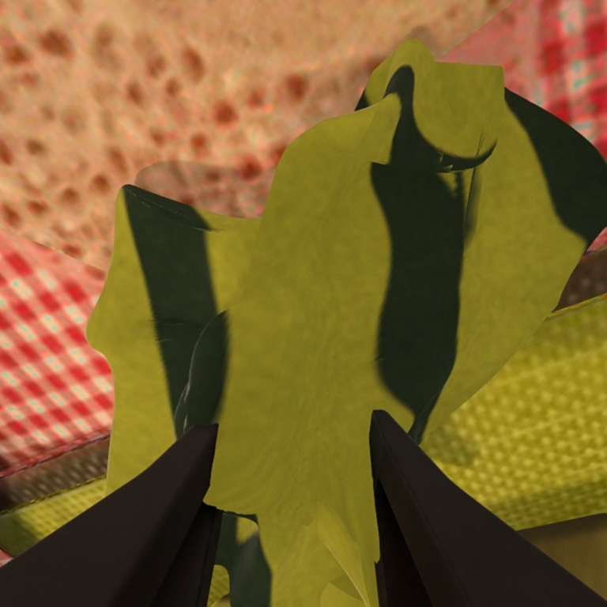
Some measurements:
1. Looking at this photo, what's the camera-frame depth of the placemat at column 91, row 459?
Maybe 19.5 cm.
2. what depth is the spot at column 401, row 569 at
9.4 cm.
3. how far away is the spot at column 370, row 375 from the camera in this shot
Roughly 11.9 cm from the viewpoint.
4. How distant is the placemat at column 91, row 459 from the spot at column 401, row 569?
Just about 14.2 cm.
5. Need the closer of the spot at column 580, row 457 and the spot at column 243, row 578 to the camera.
The spot at column 243, row 578 sits closer.
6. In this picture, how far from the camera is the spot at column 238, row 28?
It's 11.4 cm away.
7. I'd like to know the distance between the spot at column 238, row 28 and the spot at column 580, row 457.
Around 18.5 cm.
